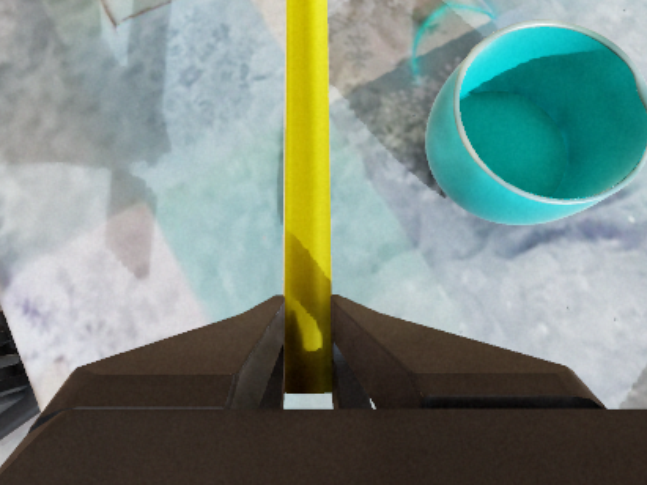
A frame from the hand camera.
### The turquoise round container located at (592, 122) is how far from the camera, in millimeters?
201 millimeters

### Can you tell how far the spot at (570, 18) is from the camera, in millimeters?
227 millimeters

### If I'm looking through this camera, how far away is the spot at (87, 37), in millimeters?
218 millimeters

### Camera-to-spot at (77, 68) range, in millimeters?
216 millimeters

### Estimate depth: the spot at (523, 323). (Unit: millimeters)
208 millimeters

